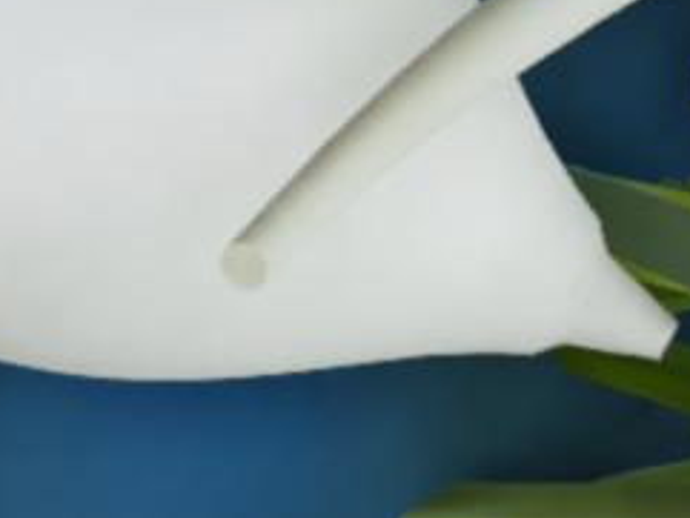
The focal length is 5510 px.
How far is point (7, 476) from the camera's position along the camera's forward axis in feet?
1.301

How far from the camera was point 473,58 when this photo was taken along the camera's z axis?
0.343 meters

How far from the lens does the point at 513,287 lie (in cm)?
37.6

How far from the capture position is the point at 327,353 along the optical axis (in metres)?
0.377

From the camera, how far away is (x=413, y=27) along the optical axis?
0.369 metres

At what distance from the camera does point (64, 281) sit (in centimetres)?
36.6

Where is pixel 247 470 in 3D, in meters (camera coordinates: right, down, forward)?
(-0.007, 0.015, 0.396)

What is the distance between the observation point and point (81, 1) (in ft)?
1.175

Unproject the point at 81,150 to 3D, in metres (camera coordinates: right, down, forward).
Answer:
(-0.017, -0.007, 0.360)

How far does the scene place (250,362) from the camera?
0.376 meters

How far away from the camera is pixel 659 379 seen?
0.392 m
